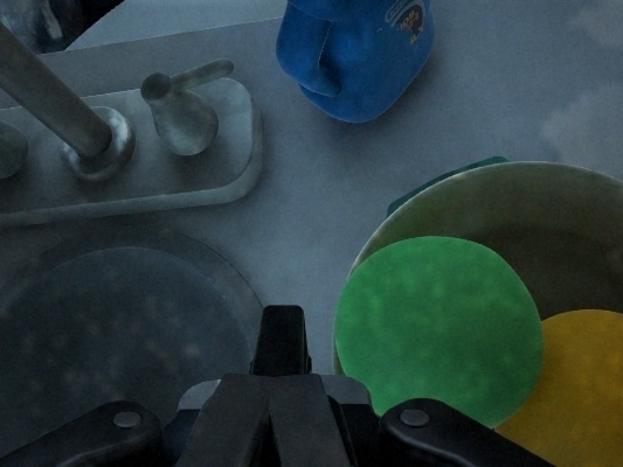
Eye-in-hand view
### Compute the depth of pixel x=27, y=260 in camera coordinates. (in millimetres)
About 393mm from the camera.

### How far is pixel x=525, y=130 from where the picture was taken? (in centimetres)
Approximately 35.4cm.

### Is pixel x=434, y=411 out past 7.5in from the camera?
No.

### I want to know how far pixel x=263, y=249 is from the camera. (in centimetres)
36.5cm or so.

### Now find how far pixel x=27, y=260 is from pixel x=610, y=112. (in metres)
My estimate is 0.288m.

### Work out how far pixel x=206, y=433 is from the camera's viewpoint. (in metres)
It's roughly 0.115m from the lens.

